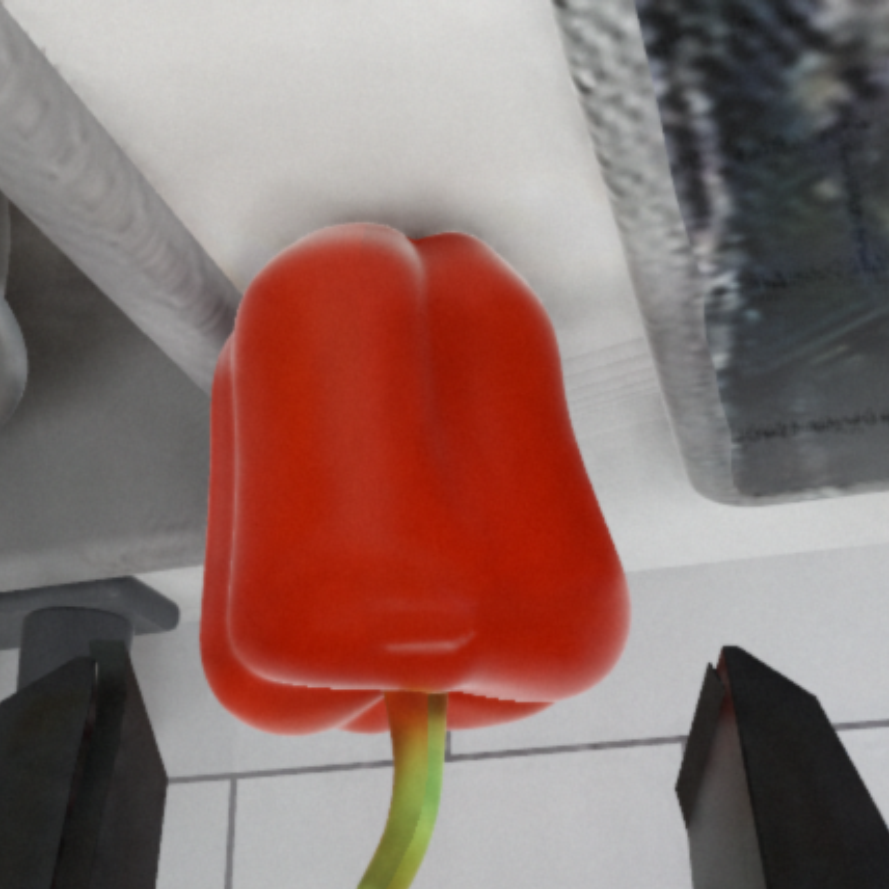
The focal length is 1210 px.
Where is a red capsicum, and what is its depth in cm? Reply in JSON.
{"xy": [414, 522], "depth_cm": 11.6}
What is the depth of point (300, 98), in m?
0.126
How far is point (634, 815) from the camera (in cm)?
23.7
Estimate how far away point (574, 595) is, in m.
0.121
